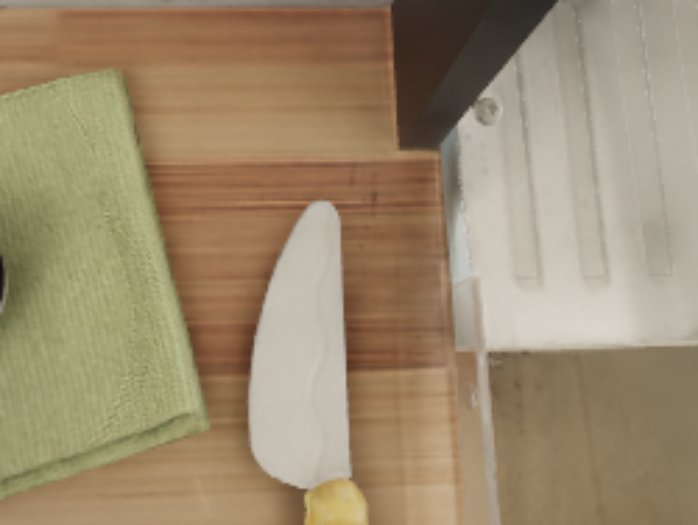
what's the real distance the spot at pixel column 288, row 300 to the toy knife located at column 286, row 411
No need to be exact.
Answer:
3 cm
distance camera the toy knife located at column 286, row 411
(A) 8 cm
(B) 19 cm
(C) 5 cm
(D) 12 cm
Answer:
B
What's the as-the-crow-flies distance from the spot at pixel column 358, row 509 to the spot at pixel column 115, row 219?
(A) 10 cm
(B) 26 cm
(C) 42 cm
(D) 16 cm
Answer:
A
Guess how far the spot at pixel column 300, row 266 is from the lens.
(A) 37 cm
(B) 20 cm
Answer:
B
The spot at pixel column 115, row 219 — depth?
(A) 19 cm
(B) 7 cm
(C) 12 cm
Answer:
A
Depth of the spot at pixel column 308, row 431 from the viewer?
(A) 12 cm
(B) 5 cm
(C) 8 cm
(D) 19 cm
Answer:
D
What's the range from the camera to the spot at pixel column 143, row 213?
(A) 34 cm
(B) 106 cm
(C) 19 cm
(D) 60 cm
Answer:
C
